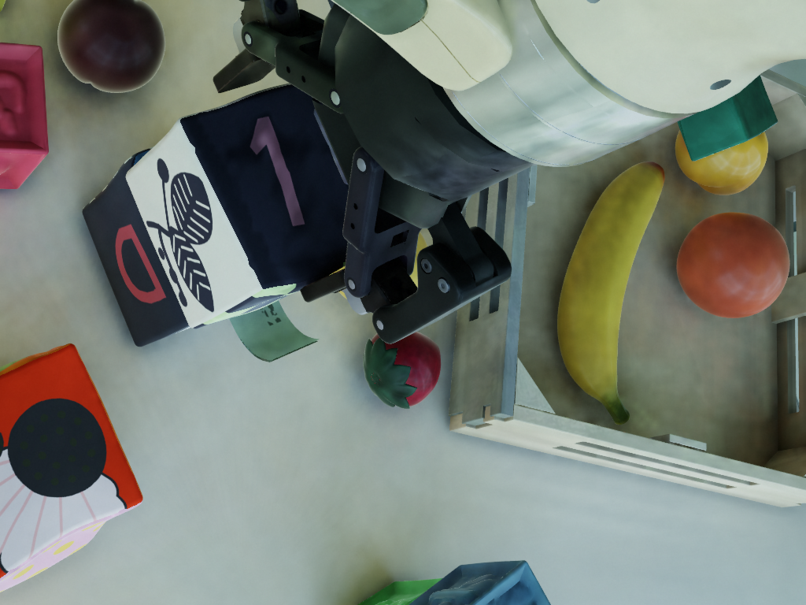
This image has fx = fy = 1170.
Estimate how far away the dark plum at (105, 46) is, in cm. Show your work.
Physical span ≈ 5.3 cm
Opposite edges: (58, 46), (165, 46)
Apparent span = 165 - 58 = 107 px
Depth = focal length · physical span / apparent span = 1170 · 5.3 / 107 = 58.0 cm
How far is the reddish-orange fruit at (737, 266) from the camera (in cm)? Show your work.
Physical span ≈ 7.1 cm
Opposite edges: (684, 239), (782, 289)
Apparent span = √((782 - 684)² + (289 - 239)²) = 110 px
Depth = focal length · physical span / apparent span = 1170 · 7.1 / 110 = 75.5 cm
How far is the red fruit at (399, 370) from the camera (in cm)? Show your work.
Physical span ≈ 4.2 cm
Opposite edges: (364, 373), (440, 368)
Apparent span = √((440 - 364)² + (373 - 368)²) = 76 px
Depth = focal length · physical span / apparent span = 1170 · 4.2 / 76 = 64.7 cm
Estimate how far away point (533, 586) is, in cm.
56.0
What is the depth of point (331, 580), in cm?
62.5
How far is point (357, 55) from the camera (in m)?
0.364
